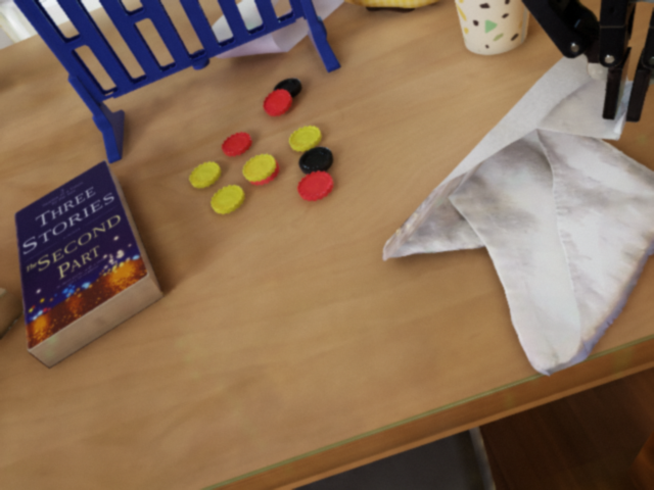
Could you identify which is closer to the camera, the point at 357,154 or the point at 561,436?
the point at 357,154

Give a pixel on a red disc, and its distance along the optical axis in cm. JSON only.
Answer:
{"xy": [242, 139], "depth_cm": 49.8}

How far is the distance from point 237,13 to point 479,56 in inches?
9.88

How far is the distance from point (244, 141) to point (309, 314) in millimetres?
225

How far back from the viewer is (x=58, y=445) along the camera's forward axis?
338mm

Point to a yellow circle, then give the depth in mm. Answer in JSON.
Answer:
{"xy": [253, 166], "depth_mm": 455}

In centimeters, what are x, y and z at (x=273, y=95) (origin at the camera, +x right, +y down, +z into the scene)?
(-5.7, -15.9, 52.0)

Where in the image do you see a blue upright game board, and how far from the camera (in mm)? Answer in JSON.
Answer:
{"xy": [209, 50], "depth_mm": 531}

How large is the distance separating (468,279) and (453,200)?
66 millimetres

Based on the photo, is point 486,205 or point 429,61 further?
point 429,61

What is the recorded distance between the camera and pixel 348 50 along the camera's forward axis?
554mm

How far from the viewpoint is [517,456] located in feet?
3.013

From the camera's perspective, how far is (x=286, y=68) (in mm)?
569

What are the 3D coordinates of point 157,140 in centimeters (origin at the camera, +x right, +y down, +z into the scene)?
(-19.0, -11.8, 55.2)

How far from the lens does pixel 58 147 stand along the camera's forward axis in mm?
609

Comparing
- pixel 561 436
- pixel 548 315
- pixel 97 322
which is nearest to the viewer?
pixel 548 315

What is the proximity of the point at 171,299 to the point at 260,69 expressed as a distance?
32.1cm

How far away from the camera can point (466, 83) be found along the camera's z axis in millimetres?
457

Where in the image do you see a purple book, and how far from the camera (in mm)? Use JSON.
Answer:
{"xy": [66, 276], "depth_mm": 405}

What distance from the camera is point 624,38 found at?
0.845 feet

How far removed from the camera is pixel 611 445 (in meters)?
0.886

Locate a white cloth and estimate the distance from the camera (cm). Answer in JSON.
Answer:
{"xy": [581, 240], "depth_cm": 31.5}
